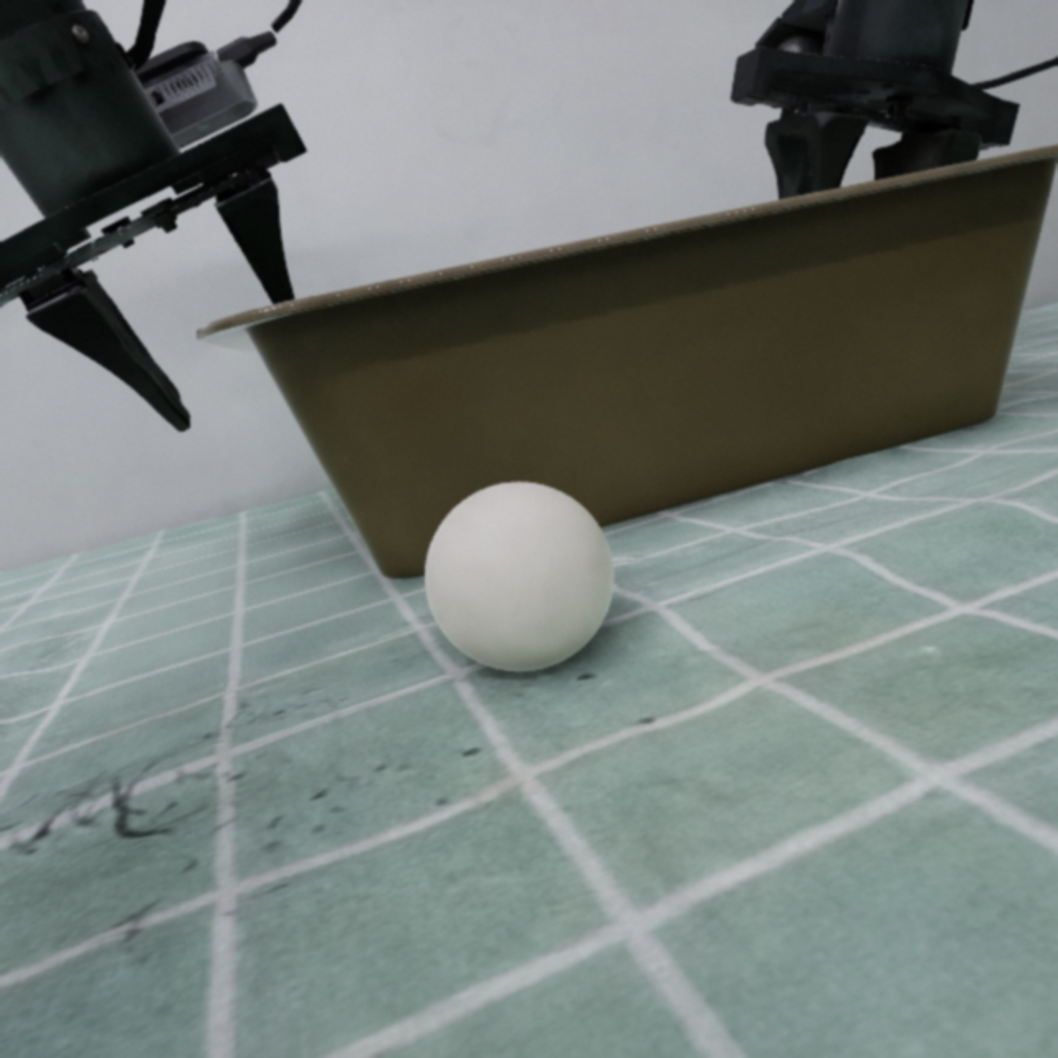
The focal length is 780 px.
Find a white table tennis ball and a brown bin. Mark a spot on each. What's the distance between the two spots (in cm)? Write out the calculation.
White table tennis ball: pixel (526, 572), depth ~ 14.7 cm
Brown bin: pixel (523, 347), depth ~ 23.3 cm
Gap in the image plane ~ 6.2 cm
Depth gap = 23.3 - 14.7 = 8.6 cm
Straight-line distance = sqrt(gap in the image plane**2 + depth gap**2) = sqrt(6.2**2 + 8.6**2) = 10.6 cm
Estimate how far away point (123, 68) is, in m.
0.28
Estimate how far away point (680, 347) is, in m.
0.25
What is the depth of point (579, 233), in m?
0.52
